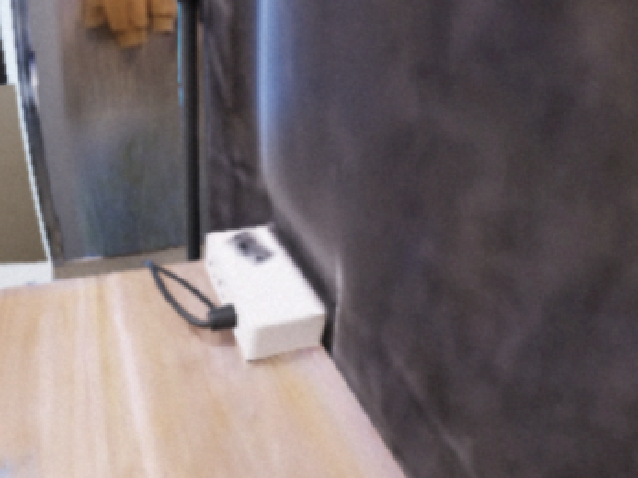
1. What's the distance from my viewpoint to the white power strip at (x=276, y=324)? Use a full sentence.
The z-distance from the camera to the white power strip at (x=276, y=324) is 36.0 cm.
2. Would you say the point at (x=530, y=280) sits under 9 cm away from the camera? (Y/N)
N.
3. Does the point at (x=546, y=13) fall at a range of less than 8 cm from the camera? (Y/N)
N.
4. Tell me the distance between the point at (x=436, y=394) and the white power strip at (x=276, y=324). Use a full sentence.
The point at (x=436, y=394) and the white power strip at (x=276, y=324) are 14.8 cm apart.
5. What's the distance to the point at (x=125, y=440) from the camera position? Use a full sentence.
Relative to the camera, the point at (x=125, y=440) sits at a depth of 29.0 cm.
6. Work out how much farther the point at (x=455, y=326) lies from the camera than the point at (x=596, y=217) does. Use a full sentence.
The additional distance from the camera to the point at (x=455, y=326), beyond the point at (x=596, y=217), is 8.4 cm.
7. farther from camera: the point at (x=256, y=116) or the point at (x=436, y=394)? Use a full sentence.
Checking the point at (x=256, y=116) against the point at (x=436, y=394), the farther from the camera turns out to be the point at (x=256, y=116).
8. How far does the point at (x=530, y=280) sit from the point at (x=125, y=440)? Use a full sentence.
The segment joining the point at (x=125, y=440) and the point at (x=530, y=280) has a length of 28.6 cm.
